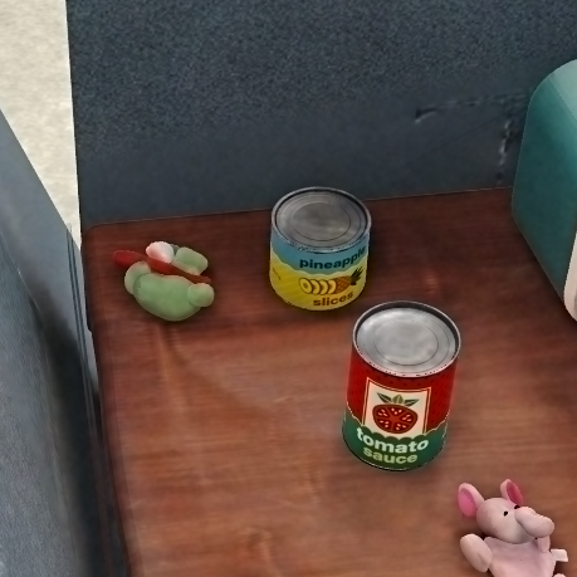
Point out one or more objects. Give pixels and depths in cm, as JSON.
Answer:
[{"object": "pink pig plush", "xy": [503, 523], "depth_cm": 99.2}, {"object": "green plush toy", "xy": [175, 270], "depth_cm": 113.7}]

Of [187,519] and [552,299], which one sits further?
[552,299]

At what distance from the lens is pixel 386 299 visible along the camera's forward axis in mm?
1161

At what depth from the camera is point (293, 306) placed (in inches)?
45.37

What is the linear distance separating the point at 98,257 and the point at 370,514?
0.918 ft

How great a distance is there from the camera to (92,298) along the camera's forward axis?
3.795 ft

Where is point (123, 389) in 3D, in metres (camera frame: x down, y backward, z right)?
(0.063, -1.094, -0.103)

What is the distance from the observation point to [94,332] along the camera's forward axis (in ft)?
3.736

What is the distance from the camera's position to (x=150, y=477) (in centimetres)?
104.3

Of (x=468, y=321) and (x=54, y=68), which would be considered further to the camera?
(x=54, y=68)

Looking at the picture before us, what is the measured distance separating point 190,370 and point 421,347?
16.5cm

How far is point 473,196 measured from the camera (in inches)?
48.83

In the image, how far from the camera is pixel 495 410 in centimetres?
109.2

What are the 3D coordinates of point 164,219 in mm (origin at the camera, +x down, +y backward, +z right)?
(-48, -1212, -86)

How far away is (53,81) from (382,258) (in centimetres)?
131.2

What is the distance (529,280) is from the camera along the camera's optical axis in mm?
1179

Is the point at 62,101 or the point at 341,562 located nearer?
the point at 341,562

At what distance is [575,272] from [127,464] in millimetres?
301
